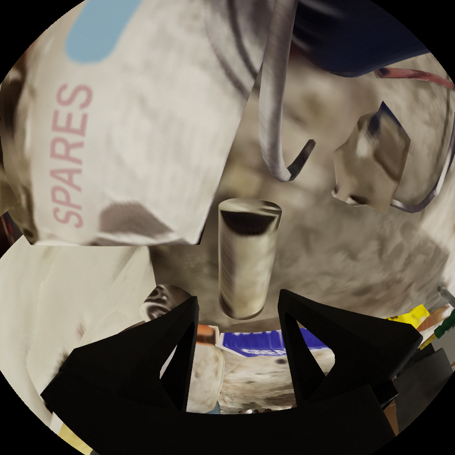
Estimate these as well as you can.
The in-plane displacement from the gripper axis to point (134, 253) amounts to 0.068 metres to the left and 0.022 metres up.
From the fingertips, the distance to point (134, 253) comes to 0.074 metres.
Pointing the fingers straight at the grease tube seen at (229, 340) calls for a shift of 0.005 metres to the left and 0.071 metres down.
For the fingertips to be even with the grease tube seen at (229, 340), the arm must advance 0.030 metres.
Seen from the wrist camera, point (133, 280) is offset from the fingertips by 0.075 metres to the left.
